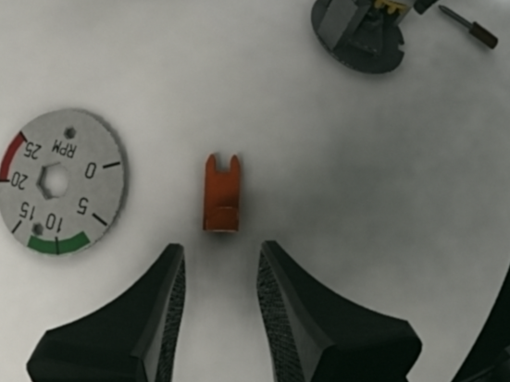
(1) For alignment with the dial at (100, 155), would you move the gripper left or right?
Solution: left
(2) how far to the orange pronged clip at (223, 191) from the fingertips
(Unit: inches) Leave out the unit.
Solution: 1.3
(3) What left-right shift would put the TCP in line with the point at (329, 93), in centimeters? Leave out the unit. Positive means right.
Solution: 6.0
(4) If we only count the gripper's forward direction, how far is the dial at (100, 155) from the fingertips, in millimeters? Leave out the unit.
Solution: 38
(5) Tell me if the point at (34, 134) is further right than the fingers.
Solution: no
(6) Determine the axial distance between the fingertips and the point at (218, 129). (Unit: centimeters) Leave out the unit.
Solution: 4.8
